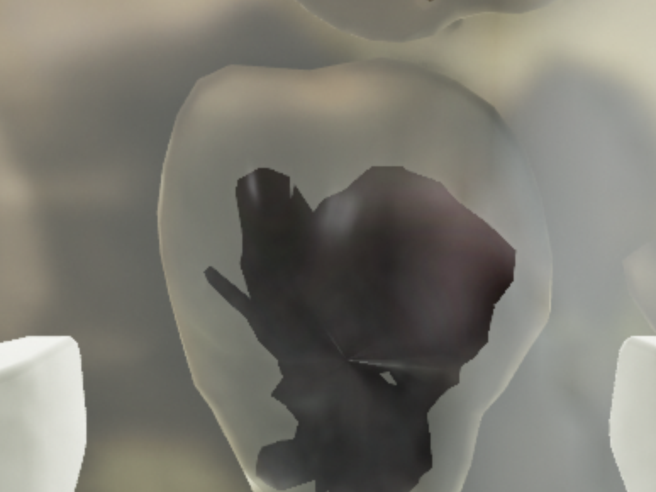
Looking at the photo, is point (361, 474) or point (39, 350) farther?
point (361, 474)

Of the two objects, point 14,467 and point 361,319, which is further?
point 361,319

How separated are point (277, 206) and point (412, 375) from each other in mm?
21

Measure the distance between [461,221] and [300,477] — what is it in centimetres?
3.1

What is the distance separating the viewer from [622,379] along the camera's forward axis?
83 millimetres

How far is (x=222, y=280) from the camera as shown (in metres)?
0.09

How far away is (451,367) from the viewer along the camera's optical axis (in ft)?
0.30

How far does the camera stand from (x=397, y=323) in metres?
0.09

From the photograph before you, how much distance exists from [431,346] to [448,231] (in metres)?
0.01

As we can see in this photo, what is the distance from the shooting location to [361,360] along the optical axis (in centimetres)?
8.9

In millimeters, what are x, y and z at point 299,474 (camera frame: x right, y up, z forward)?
(-3, -22, 95)

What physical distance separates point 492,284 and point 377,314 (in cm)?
1.0

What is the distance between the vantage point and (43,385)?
0.07 m

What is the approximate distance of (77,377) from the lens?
8.1 cm

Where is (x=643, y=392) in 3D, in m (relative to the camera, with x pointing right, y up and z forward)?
(0.025, -0.012, 0.078)

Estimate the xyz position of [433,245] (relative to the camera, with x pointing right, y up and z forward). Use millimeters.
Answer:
(9, 0, 84)

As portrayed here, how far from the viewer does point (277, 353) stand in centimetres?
9.0

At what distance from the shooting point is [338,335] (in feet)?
0.29

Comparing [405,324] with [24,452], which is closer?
[24,452]

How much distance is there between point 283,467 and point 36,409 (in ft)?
0.11
